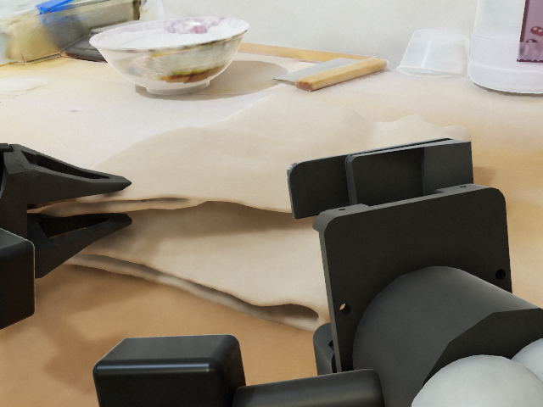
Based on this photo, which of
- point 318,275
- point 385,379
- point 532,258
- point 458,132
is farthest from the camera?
point 458,132

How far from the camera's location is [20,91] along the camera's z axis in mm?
886

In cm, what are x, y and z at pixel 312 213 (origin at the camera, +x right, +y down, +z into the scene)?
(1.5, 0.4, 21.5)

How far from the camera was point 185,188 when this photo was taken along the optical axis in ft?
1.307

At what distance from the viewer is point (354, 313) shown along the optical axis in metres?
0.192

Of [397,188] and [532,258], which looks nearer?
[397,188]

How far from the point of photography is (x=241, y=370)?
0.596 feet

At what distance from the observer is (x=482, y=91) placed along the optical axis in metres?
0.736

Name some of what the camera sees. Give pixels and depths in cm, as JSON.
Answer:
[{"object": "white bowl", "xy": [166, 75], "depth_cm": 77.0}, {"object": "dough scraper", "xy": [336, 68], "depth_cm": 83.6}]

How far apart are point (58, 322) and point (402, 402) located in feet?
0.878

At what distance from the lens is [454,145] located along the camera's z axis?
0.212 m

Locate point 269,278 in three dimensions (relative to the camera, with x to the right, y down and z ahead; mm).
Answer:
(-1, 46, 357)

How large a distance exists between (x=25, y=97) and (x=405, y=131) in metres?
0.615

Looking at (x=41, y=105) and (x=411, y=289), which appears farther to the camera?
(x=41, y=105)

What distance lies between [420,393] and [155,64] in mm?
671

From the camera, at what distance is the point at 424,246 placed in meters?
0.195

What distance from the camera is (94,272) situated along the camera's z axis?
1.362 ft

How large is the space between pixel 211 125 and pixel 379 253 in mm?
347
